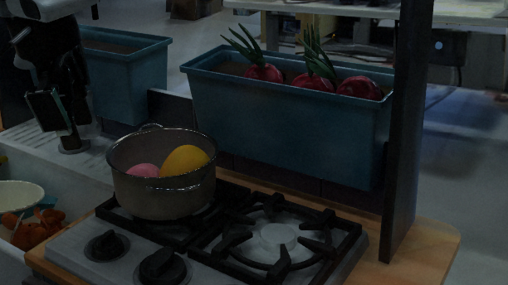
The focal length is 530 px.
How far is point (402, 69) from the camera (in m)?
0.482
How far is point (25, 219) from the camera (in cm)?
74.6
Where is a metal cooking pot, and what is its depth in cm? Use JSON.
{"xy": [153, 147], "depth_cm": 66.8}
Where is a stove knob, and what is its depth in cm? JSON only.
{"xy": [154, 269], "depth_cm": 50.4}
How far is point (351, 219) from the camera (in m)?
0.621
